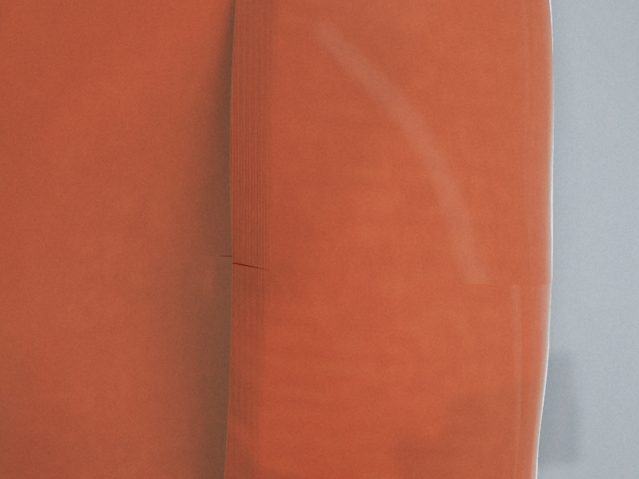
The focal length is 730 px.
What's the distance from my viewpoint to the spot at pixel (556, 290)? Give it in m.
~0.13 m
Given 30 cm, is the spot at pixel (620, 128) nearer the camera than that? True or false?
True
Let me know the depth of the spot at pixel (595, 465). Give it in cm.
~13 cm
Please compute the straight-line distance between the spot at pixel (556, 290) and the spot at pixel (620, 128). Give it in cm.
~3 cm
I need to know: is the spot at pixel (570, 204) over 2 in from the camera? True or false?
True
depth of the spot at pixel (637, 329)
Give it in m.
~0.13 m
